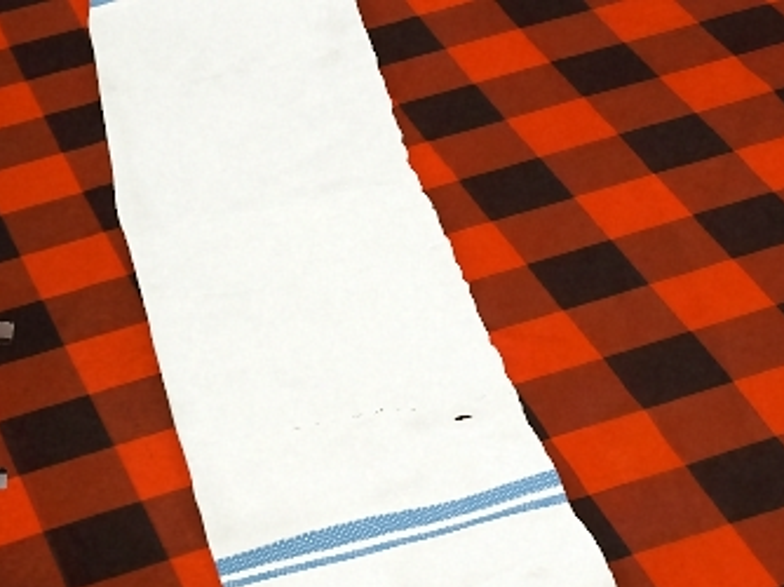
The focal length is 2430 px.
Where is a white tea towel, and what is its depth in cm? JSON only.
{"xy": [224, 160], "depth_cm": 116.6}
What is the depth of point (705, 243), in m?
1.083
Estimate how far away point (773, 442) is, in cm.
97.0
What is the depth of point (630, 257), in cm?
108.0
